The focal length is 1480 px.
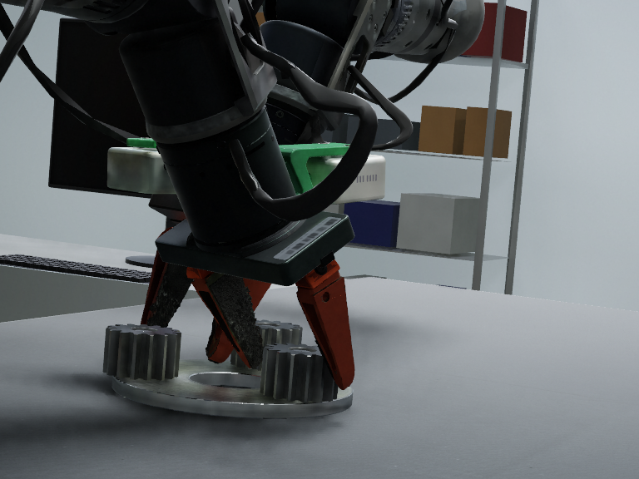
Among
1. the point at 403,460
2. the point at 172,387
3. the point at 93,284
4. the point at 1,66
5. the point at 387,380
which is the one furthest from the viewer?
the point at 93,284

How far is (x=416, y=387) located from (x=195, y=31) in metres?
0.313

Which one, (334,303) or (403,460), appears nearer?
(403,460)

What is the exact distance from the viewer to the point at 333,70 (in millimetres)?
894

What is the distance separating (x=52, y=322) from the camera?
1.072m

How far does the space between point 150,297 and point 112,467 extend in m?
0.268

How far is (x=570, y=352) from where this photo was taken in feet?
3.745

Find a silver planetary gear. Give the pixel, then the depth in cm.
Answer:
(126, 348), 81.3 cm

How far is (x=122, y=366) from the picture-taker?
813 millimetres

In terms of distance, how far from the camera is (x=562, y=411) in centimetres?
87.8

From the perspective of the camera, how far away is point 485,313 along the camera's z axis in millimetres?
1354

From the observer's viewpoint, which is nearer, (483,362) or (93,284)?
(483,362)

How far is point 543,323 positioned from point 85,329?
0.457m

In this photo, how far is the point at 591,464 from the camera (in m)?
0.733

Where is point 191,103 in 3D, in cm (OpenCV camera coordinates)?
(-6.2, -6.6, 71.1)

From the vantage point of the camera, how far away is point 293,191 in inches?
29.94

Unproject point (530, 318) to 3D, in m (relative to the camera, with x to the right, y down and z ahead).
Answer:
(0.192, 0.072, 1.344)

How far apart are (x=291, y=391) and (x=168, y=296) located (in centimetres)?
14.9
